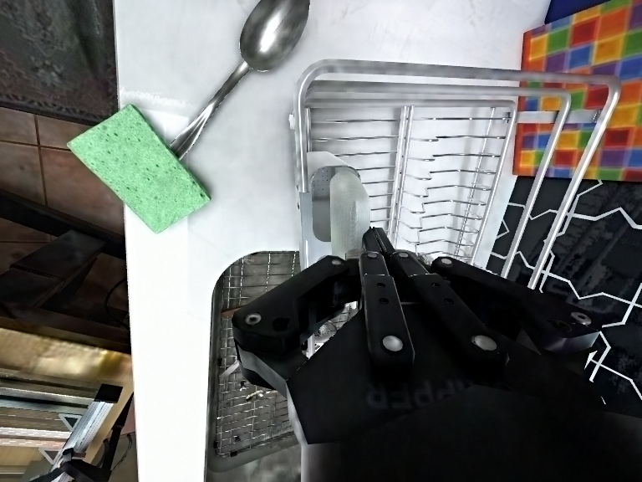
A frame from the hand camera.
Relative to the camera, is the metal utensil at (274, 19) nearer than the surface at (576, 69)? Yes
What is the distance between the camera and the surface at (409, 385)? Around 2.6 inches
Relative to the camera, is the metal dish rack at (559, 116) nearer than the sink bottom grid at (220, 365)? Yes
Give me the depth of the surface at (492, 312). Around 4.4 inches
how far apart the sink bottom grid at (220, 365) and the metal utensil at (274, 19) Around 26.2 inches
